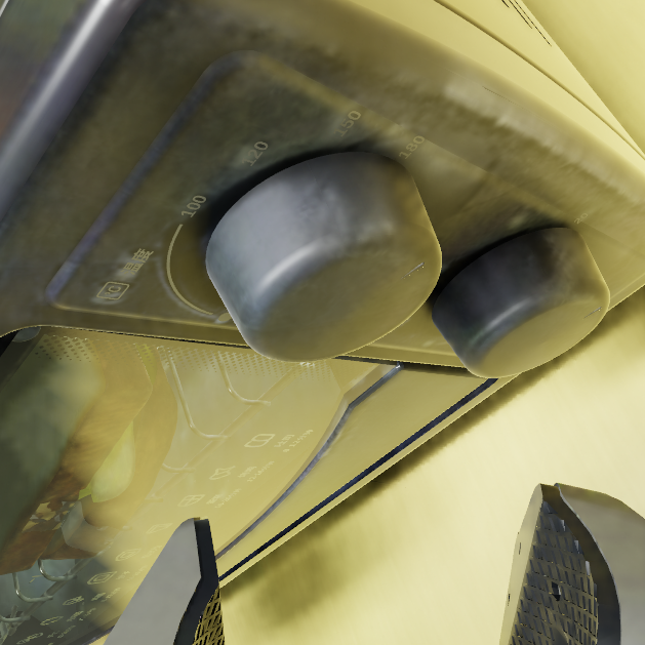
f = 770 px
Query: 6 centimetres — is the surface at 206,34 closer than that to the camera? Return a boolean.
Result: False
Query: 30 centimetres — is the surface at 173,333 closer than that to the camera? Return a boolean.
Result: True
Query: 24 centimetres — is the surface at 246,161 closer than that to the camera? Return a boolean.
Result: True
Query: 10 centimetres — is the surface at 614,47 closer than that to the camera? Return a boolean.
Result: False
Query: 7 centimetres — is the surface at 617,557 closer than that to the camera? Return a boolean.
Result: False
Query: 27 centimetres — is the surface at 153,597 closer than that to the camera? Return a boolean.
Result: True
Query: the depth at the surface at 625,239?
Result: About 18.3 centimetres
